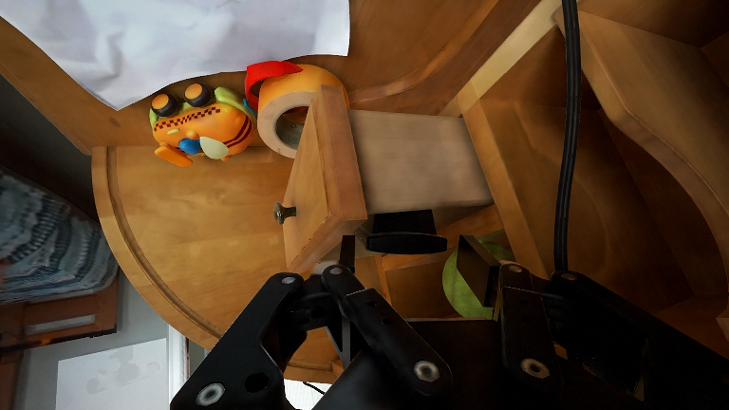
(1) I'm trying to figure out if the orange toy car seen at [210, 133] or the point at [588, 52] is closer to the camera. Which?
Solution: The point at [588, 52]
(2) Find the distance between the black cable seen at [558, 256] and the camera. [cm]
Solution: 13.4 cm
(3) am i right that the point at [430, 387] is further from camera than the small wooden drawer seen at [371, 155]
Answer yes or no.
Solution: No
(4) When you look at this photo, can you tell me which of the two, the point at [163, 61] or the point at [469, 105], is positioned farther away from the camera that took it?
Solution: The point at [163, 61]
